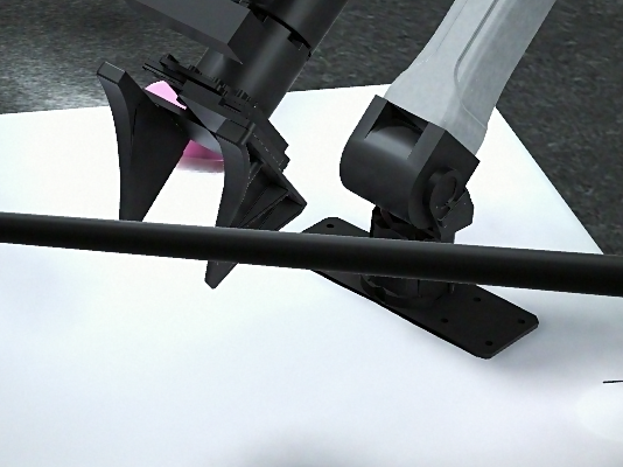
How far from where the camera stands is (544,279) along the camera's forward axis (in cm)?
78.7

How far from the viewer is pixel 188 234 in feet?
3.044

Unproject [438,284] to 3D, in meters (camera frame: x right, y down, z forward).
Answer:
(0.092, 0.037, 1.702)

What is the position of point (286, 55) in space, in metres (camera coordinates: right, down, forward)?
(-0.016, -0.111, 1.454)

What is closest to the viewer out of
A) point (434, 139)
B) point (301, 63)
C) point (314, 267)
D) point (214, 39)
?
point (314, 267)

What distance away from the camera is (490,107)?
1.660m

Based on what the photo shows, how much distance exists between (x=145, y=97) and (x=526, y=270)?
2.325 feet

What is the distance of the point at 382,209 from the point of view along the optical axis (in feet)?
5.551

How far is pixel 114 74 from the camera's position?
4.745ft

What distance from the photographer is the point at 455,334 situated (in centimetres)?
167.2

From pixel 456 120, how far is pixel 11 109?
1901 mm

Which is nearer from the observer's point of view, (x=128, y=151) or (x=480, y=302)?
(x=128, y=151)

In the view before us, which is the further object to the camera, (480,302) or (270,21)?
(480,302)

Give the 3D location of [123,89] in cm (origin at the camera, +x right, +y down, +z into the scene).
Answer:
(-11.7, -8.9, 144.9)

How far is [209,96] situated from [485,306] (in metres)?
0.373

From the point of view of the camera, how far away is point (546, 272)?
30.92 inches

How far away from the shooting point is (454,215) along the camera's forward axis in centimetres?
164.7

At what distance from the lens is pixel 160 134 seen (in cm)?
149.8

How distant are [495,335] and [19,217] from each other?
2.338ft

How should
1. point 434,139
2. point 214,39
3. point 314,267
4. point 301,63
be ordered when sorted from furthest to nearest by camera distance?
point 434,139
point 301,63
point 214,39
point 314,267

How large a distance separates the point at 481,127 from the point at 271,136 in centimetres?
24.4

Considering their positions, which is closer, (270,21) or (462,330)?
(270,21)

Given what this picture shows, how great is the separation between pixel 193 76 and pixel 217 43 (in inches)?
2.00
